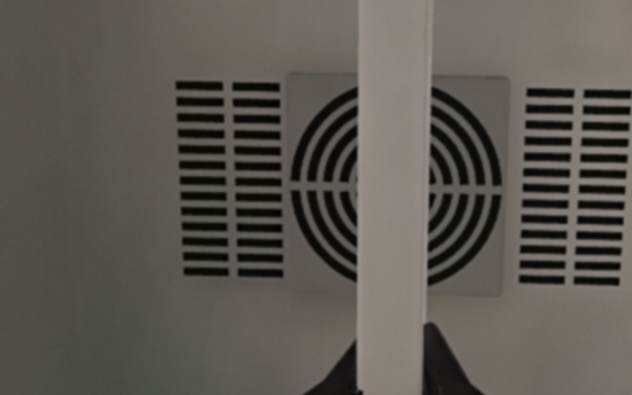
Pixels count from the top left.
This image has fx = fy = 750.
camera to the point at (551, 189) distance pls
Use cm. That's 31.5 cm.
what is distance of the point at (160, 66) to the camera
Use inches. I'd say 13.4 in.
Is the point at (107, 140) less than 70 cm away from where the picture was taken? yes
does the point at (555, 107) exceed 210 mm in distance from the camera yes
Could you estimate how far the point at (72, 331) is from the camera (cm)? It's roughly 34.9 cm from the lens.
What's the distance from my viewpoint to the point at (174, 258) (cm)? I'd estimate 35.0 cm.
